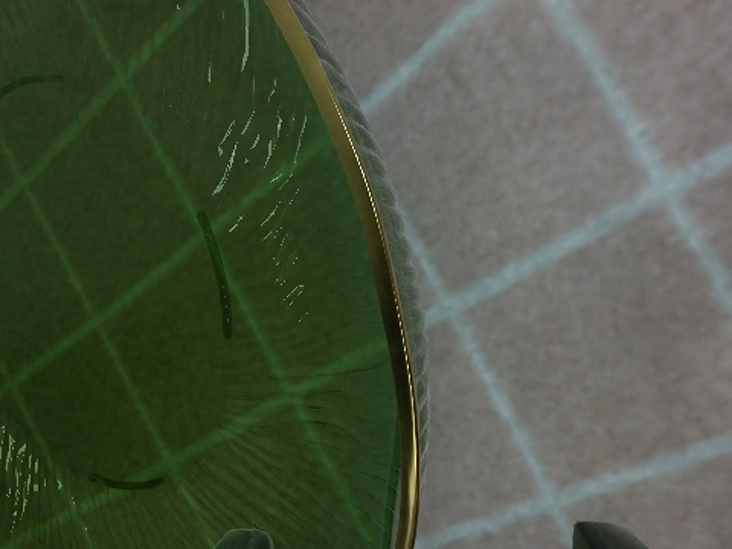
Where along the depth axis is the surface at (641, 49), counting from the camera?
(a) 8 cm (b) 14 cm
(b) 14 cm
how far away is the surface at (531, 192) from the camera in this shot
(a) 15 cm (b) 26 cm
(a) 15 cm
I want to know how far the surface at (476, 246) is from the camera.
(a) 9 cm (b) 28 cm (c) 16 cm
(c) 16 cm
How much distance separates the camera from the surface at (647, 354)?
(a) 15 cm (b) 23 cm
(a) 15 cm
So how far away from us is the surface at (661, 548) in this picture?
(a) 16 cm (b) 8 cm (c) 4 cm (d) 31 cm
(a) 16 cm
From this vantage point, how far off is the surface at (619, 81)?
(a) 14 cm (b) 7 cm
(a) 14 cm
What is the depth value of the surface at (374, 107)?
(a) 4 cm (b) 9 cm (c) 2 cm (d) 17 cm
(d) 17 cm
